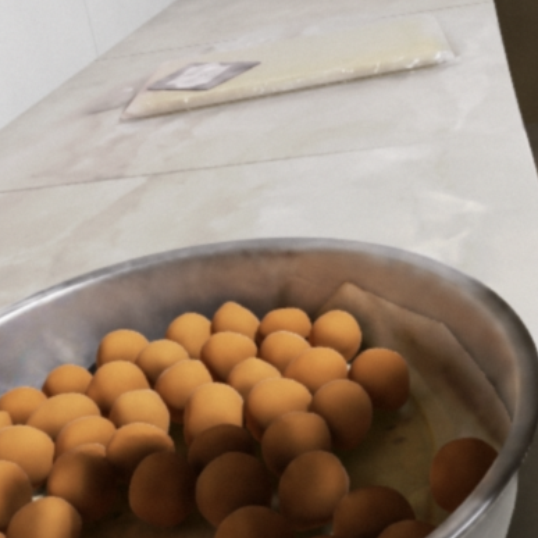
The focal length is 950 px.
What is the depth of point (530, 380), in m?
0.321
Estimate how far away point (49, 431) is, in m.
0.409
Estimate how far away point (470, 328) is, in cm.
39.3
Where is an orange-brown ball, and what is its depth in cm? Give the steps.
Pixel: (77, 484)
Edges: (68, 450), (94, 520)
Span in the image = sqrt((94 - 68)**2 + (520 - 450)**2) = 75 px
True span ~ 2.9 cm
Distance from the camera = focal length * true span / span in the image = 950 * 2.9 / 75 = 36.7 cm
